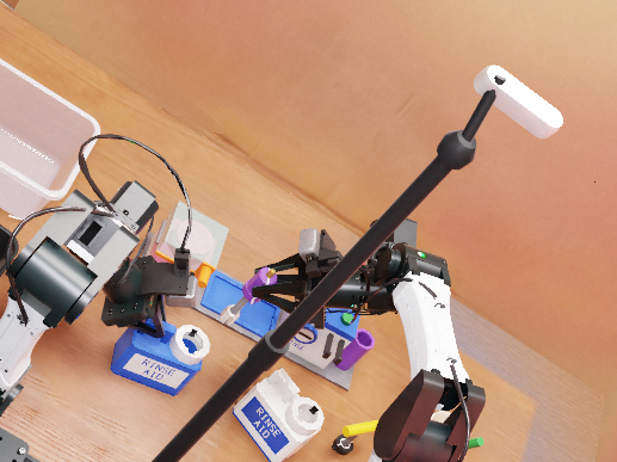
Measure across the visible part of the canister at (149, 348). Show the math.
True span: about 12.6 cm
Endpoints: (120, 337), (201, 368)
Span in the image = sqrt((201 - 120)^2 + (368 - 337)^2) = 87 px
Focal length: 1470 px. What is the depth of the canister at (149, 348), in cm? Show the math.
Distance = focal length * true span / span in the image = 1470 * 12.6 / 87 = 212.9 cm
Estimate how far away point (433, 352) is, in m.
1.803
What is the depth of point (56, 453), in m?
1.989
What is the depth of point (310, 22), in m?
2.245
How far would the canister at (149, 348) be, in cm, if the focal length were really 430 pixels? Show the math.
Distance = focal length * true span / span in the image = 430 * 12.6 / 87 = 62.3 cm
